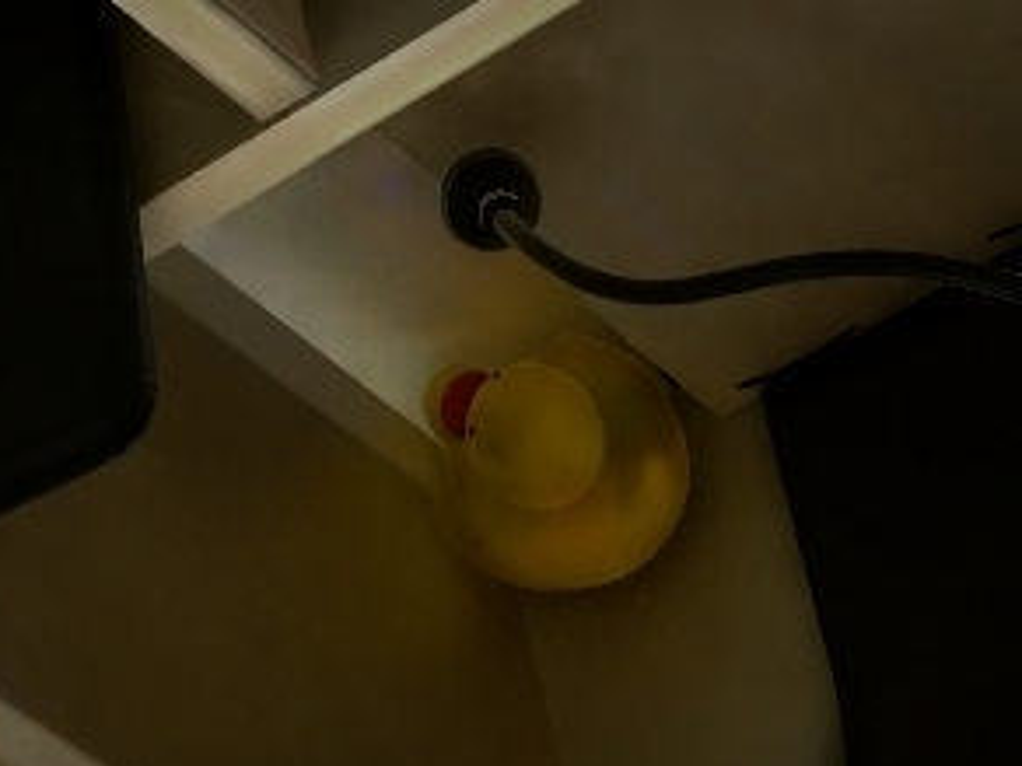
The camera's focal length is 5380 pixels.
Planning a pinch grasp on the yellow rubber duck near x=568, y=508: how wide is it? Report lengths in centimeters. 8
